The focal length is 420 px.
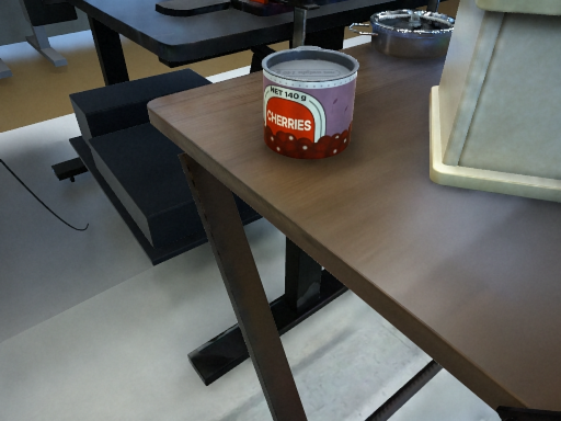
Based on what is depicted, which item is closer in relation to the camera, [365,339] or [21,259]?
[365,339]

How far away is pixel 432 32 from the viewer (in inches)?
17.03

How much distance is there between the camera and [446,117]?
284 millimetres

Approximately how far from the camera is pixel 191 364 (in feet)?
3.04

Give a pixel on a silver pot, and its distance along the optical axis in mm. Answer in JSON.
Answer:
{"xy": [430, 48], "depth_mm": 446}

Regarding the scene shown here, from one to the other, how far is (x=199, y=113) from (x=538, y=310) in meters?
0.28

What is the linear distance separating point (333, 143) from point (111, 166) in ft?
3.15

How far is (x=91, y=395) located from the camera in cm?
89.7

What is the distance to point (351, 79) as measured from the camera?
0.27m

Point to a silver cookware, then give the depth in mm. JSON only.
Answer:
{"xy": [432, 19], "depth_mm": 476}

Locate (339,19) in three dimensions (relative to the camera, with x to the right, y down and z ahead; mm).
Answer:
(75, -243, 529)

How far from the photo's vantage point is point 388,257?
0.21 meters

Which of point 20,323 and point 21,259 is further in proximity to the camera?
point 21,259

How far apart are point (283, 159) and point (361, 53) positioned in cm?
25.2

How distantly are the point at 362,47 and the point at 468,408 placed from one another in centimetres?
76.7

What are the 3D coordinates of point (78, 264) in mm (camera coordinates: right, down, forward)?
(-590, 158, 1215)

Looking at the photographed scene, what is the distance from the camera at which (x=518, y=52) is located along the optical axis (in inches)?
8.60

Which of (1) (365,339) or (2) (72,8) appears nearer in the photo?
(2) (72,8)

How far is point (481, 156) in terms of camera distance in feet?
0.84
